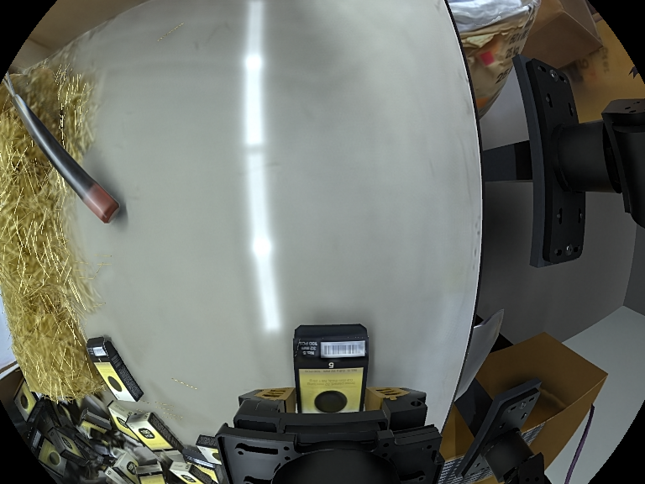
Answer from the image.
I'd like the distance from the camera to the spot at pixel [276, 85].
about 161 mm

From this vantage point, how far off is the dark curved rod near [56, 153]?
about 117 mm

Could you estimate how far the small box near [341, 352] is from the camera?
about 151 mm

